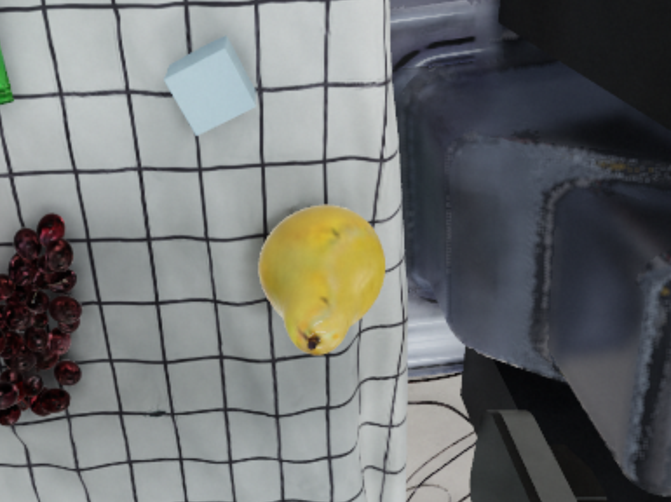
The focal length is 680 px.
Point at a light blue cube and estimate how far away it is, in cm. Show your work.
Position in the image: (201, 81)
Endpoints: (193, 52), (226, 119)
Size in the image = sqrt((226 - 193)^2 + (119 - 52)^2) = 75 px
True size: about 4.1 cm
Depth = focal length * true size / size in the image = 680 * 4.1 / 75 = 37.2 cm
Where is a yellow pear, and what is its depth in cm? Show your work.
Position in the image: (345, 267)
Endpoints: (279, 314), (369, 224)
Size in the image = sqrt((369 - 279)^2 + (314 - 224)^2) = 127 px
True size: about 7.3 cm
Depth = focal length * true size / size in the image = 680 * 7.3 / 127 = 39.1 cm
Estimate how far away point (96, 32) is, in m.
0.371
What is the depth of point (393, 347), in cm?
51.4
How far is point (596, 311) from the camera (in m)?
0.528
